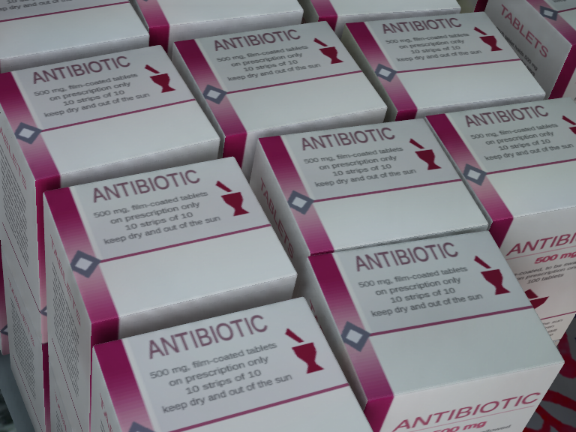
Estimate the camera's range to the point at 194,4. A rough figure will do. -> roughly 41 cm
distance camera the point at 505,18
A rough figure will do. -> roughly 47 cm
Guess how far the point at 274,195 is from the lens. A rough figure will do. -> roughly 36 cm
